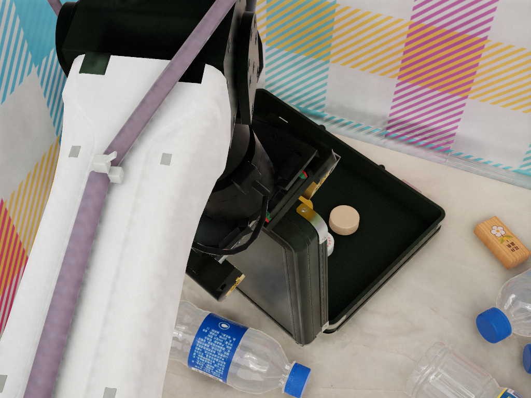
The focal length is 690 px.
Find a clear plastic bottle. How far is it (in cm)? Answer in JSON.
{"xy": [239, 368], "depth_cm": 64.5}
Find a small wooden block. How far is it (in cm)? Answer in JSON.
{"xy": [485, 230], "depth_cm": 78.7}
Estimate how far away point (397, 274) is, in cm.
76.9
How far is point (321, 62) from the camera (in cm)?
88.2
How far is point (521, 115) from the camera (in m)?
0.82
